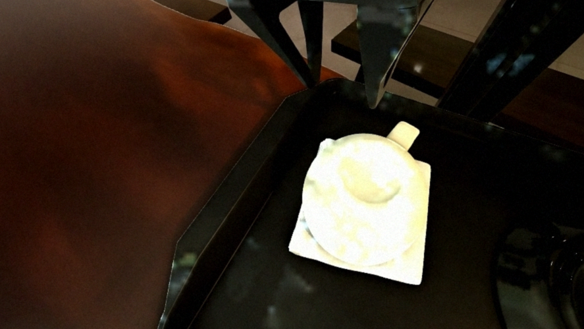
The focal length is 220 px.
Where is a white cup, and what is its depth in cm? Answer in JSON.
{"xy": [354, 179], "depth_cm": 14.5}
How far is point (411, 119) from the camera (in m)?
0.261
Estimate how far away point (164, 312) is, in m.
0.161
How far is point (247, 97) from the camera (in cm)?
29.8
